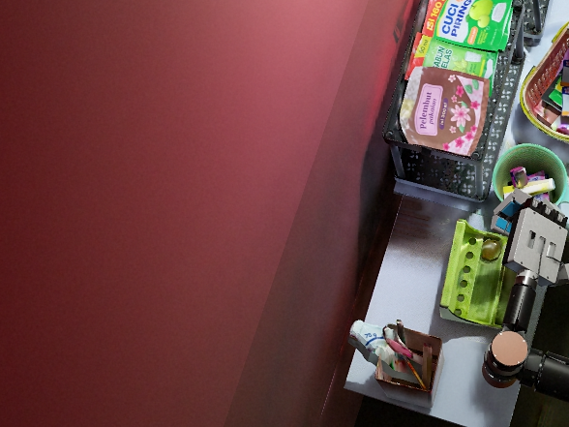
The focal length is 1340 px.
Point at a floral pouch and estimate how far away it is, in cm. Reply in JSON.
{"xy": [432, 112], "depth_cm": 259.9}
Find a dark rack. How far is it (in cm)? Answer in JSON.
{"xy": [396, 138], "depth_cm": 261.0}
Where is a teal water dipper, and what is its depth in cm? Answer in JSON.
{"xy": [537, 153], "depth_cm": 276.1}
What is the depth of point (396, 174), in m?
2.867
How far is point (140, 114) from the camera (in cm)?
146.4
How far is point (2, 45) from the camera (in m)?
1.124
